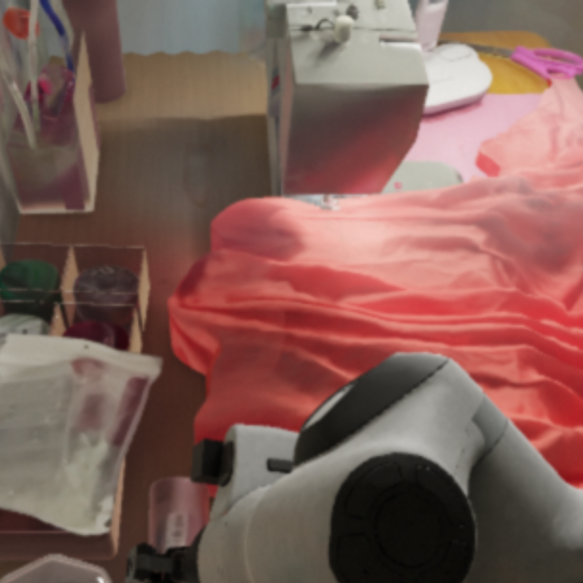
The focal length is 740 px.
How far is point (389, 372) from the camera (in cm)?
41.2
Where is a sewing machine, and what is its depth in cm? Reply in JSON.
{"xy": [376, 91], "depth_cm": 62.5}
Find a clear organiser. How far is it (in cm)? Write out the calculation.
Position in the image: (66, 139)
Opposite edges: (27, 11), (59, 213)
Size in the image = sqrt((59 - 27)^2 + (213 - 11)^2) = 205 px
Physical size ≈ 23.5 cm
Depth = focal length * physical size / size in the image = 740 * 23.5 / 205 = 84.8 cm
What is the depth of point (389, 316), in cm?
70.7
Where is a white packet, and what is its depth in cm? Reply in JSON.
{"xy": [62, 478], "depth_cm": 62.3}
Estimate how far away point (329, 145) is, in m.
0.67
